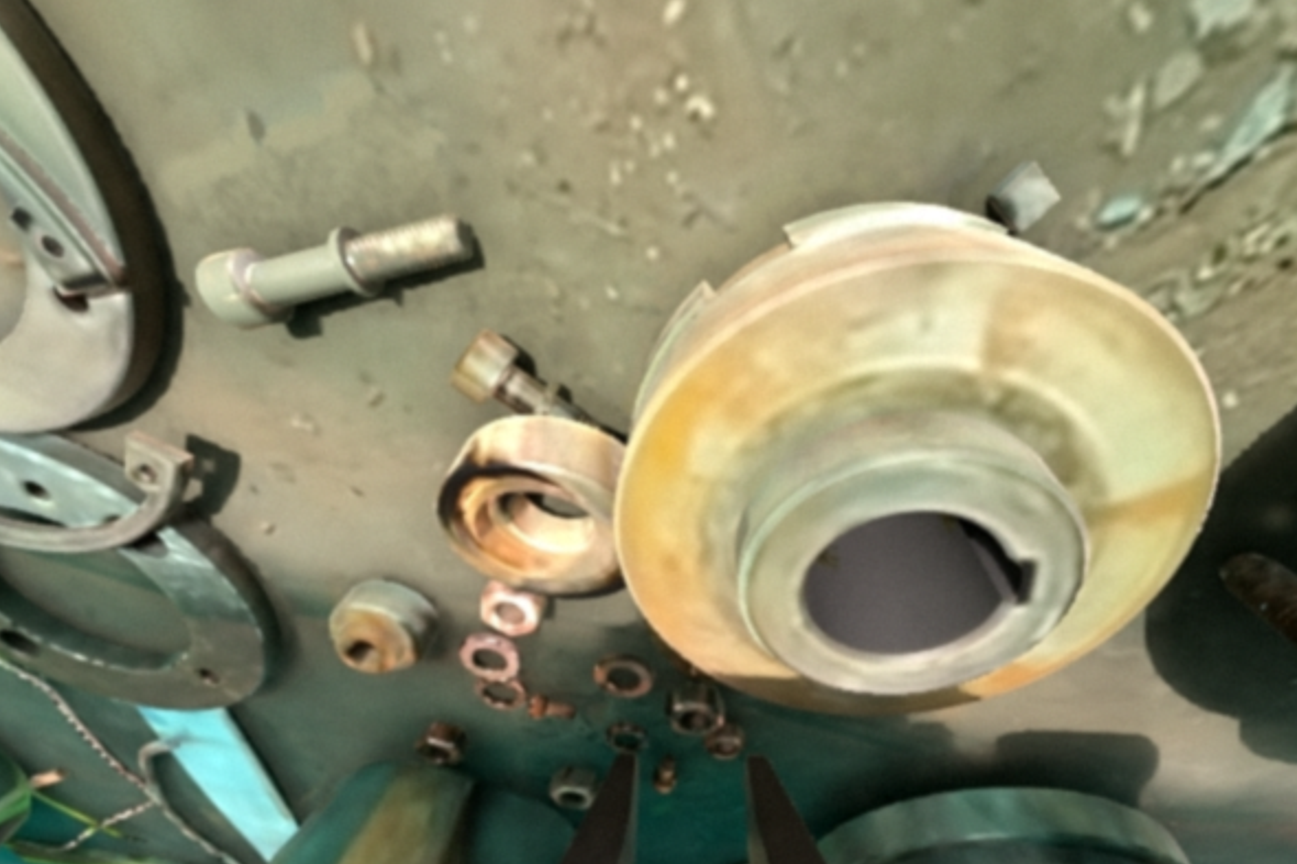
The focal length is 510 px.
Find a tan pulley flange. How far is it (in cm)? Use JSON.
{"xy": [906, 440], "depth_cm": 4.2}
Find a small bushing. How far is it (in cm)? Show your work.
Position in the image: (381, 643)
Edges: (347, 593), (417, 663)
Apparent size = √((417 − 347)² + (663 − 593)²) = 99 px
Real size ≈ 2.0 cm
Depth = focal length × real size / apparent size = 510 × 2.0 / 99 = 10.3 cm
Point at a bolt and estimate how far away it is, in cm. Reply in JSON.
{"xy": [486, 348], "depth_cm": 7.1}
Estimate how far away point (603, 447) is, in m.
0.075
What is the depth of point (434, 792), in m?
0.140
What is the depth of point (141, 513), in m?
0.092
